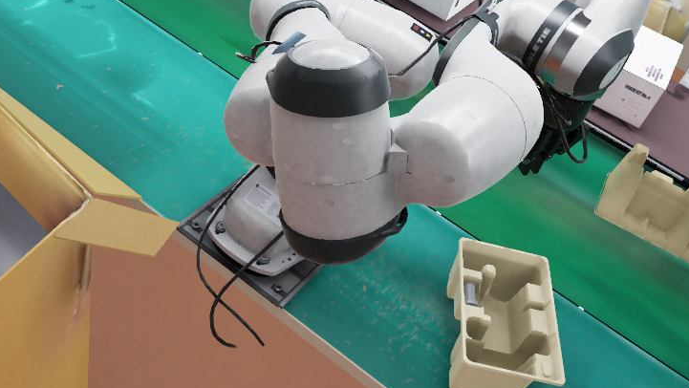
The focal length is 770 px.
<question>Now find how far the tan tray at column 521, row 301 is from pixel column 616, row 90. (Unit: millimeters)</question>
<answer>686 mm</answer>
<question>Which is nearer to us in this shot, the tan tray at column 521, row 301 or pixel column 442, row 138?</question>
<answer>I'd say pixel column 442, row 138.</answer>
<question>Which one is farther, camera-wise: pixel column 482, row 261 or pixel column 82, row 364?</question>
<answer>Pixel column 82, row 364, by depth.</answer>
<question>Please tell me the depth of pixel column 454, row 363 as seen from the camera. (Unit: millimeters)</question>
<answer>1064 mm, roughly.</answer>
<question>At what distance from the camera does pixel column 473, row 120 appear? (Unit: millimeters)</question>
<answer>Around 682 mm.</answer>
<question>From pixel column 82, row 364, how far is pixel column 442, row 138? (Unit: millimeters)</question>
<answer>approx 1014 mm</answer>
